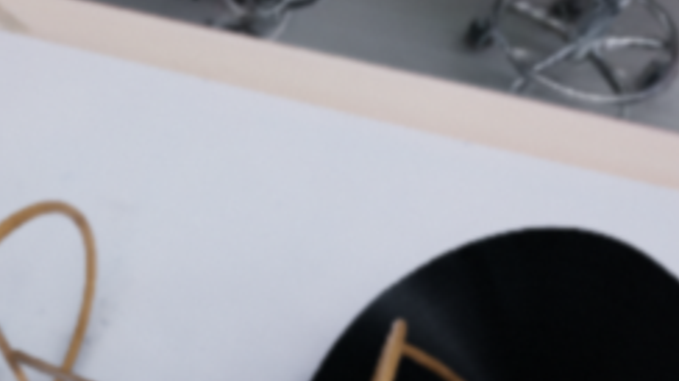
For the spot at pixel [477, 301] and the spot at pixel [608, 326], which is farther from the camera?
the spot at pixel [477, 301]

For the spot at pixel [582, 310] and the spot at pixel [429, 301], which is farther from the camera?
the spot at pixel [429, 301]

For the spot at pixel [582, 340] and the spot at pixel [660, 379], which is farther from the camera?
the spot at pixel [582, 340]

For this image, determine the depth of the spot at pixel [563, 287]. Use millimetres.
308 millimetres

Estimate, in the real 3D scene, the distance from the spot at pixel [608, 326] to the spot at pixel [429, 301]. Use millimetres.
113 millimetres

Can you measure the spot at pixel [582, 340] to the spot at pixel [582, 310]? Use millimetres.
13 millimetres

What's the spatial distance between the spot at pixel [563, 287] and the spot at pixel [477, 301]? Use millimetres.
58 millimetres

